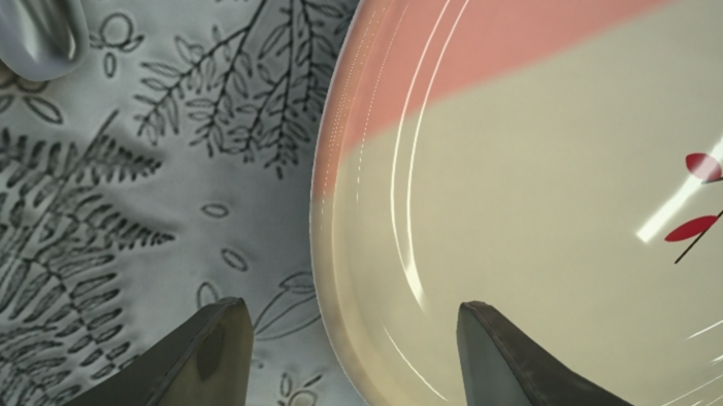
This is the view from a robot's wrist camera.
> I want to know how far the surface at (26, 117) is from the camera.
176 millimeters
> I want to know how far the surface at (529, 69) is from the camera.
167 millimeters
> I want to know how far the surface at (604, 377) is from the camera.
236 millimeters
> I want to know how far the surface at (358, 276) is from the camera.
176 millimeters
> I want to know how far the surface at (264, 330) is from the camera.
222 millimeters
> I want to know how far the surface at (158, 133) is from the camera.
187 millimeters
